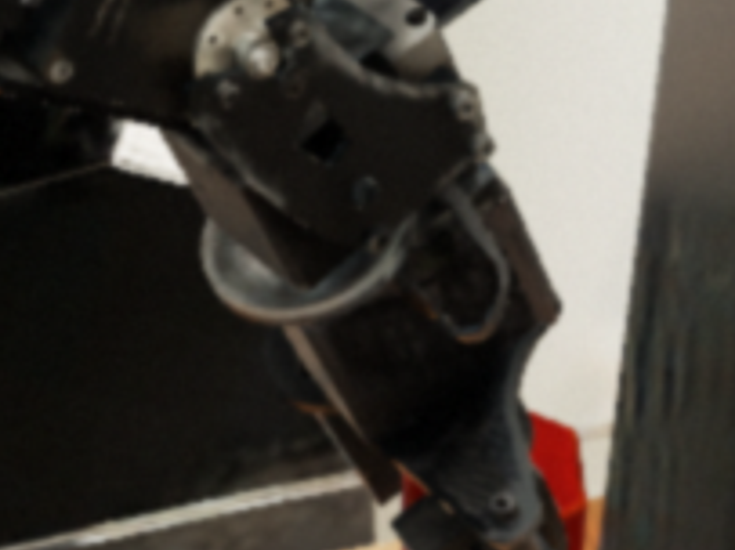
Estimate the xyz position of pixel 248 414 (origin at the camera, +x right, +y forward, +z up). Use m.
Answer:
(-0.041, 0.955, -0.048)

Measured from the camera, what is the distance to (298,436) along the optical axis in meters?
0.972

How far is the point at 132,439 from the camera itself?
3.089 ft

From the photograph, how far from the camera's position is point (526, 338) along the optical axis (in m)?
0.525

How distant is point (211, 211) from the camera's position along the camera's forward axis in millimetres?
492

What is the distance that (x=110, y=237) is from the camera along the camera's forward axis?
87.8 centimetres

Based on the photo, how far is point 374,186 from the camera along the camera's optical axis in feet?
1.525

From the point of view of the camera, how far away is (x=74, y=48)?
1.366 feet

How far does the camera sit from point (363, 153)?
1.518ft

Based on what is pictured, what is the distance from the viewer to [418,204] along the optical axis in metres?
0.479

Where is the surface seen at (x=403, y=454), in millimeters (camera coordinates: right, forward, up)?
(7, 518, -34)

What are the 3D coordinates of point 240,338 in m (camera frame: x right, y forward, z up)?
(-0.042, 0.929, -0.021)
